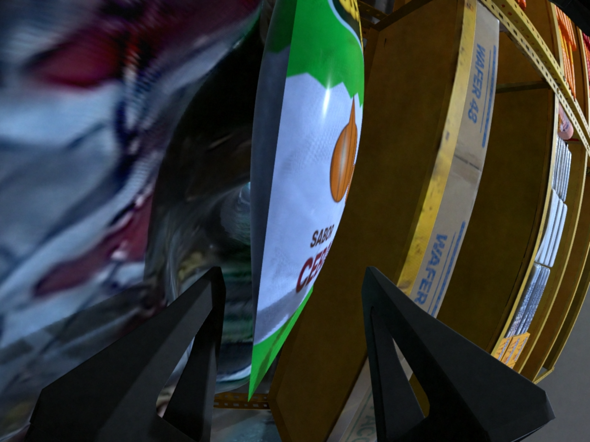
Tell me the distance from the viewpoint to the snack bag @ <323, 155>. Use cm.
Answer:
8.5
Tell me the distance from the viewpoint to the point at <265, 410>. Use cm.
Answer:
66.6
Tell me the distance from the viewpoint to the yellow steel rack @ <536, 64>. Use cm.
Answer:
33.5
Tell me the distance from the viewpoint to the point at <561, 184>. Use cm.
Answer:
44.2
Tell me the distance from the viewpoint to the point at <218, 265>. Use cm.
Answer:
19.6
Tell me the distance from the viewpoint to the point at <430, 89>. Use cm.
Answer:
34.1
